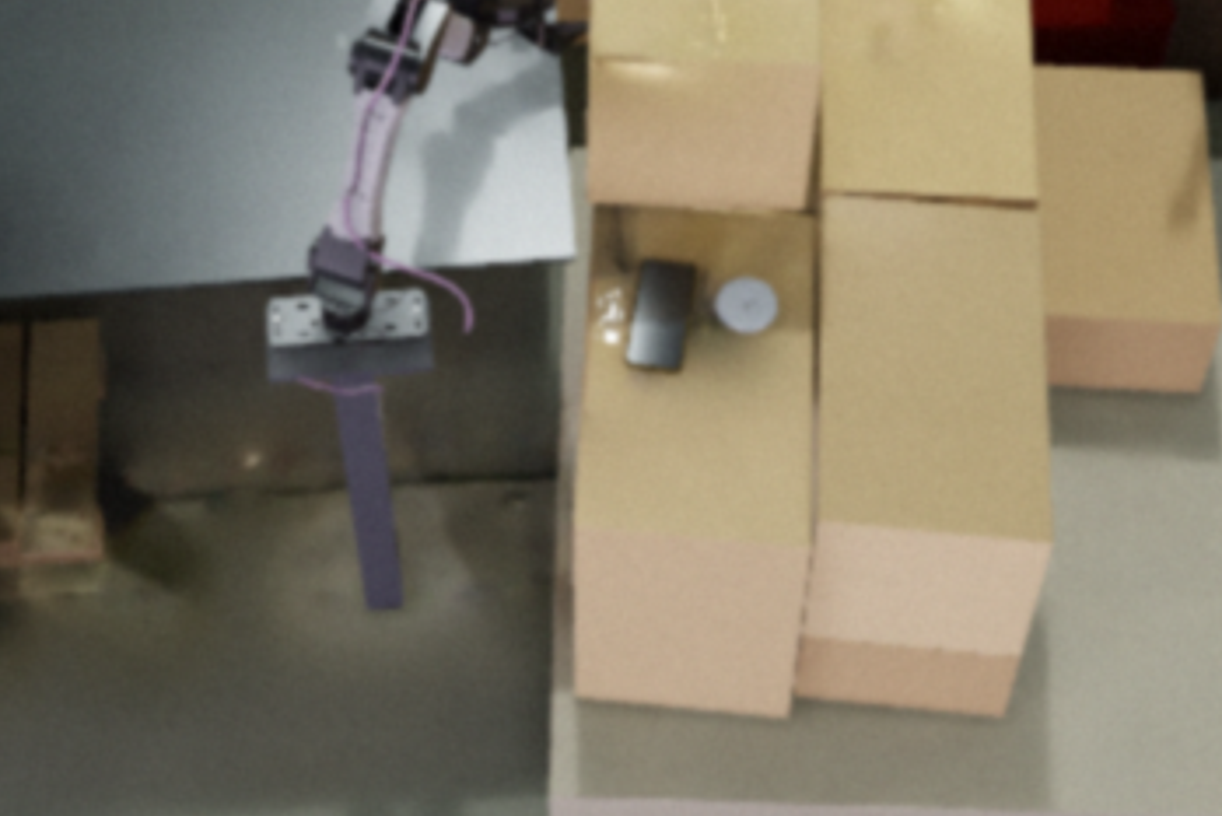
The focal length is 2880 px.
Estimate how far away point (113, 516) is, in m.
4.386
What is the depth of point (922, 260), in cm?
378.2
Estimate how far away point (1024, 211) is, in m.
3.818
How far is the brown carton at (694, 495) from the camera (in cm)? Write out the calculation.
Real size ≈ 69.7 cm
Endpoints: (681, 707), (712, 210)
Apparent size = √((712 - 681)² + (707 - 210)²) = 498 px
Distance = focal length × real size / apparent size = 2880 × 69.7 / 498 = 403.1 cm
